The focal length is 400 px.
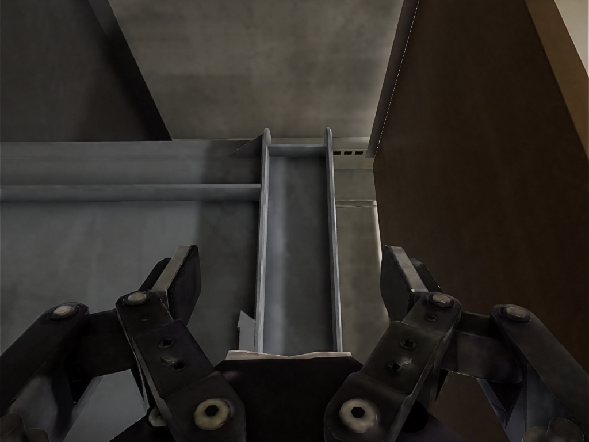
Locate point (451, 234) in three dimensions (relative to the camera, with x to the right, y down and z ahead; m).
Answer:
(0.180, 0.015, 0.454)

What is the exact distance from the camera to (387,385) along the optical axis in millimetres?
78

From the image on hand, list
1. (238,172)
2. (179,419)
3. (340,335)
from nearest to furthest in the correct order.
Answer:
(179,419) < (340,335) < (238,172)

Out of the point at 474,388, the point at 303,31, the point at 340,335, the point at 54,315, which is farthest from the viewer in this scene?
the point at 303,31

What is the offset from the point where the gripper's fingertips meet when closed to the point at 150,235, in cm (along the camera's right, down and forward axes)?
(-8.8, -0.6, 7.7)

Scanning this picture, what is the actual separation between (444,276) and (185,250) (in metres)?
0.400

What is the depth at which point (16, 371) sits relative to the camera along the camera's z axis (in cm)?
8.9

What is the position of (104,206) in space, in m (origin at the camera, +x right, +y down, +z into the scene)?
(-0.123, -0.009, 0.257)

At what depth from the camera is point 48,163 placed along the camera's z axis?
0.272 meters

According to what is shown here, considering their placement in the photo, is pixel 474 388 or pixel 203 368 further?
pixel 474 388

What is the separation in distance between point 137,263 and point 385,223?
0.631 meters

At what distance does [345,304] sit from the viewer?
822mm

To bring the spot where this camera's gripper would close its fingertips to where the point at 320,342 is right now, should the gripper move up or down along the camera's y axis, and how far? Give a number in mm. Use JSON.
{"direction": "down", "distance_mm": 50}

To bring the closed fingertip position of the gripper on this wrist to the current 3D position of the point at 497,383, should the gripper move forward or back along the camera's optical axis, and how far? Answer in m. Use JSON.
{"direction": "back", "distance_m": 0.057}

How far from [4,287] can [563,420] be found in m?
0.273

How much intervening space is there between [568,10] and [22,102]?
78.0cm

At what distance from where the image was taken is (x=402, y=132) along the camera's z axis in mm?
671

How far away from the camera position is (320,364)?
9.5 centimetres

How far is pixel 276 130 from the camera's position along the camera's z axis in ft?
2.912

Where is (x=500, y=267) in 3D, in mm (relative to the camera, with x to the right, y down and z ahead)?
(179, 40, 344)

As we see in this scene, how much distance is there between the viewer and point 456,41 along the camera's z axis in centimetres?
43.8

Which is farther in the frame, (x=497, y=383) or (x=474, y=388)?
(x=474, y=388)

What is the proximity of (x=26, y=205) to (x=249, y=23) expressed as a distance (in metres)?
0.508

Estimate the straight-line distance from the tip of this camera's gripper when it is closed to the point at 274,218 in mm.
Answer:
78

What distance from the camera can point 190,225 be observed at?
25.0 centimetres

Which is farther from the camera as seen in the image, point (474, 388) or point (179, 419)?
point (474, 388)

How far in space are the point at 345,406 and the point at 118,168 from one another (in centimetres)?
24.6
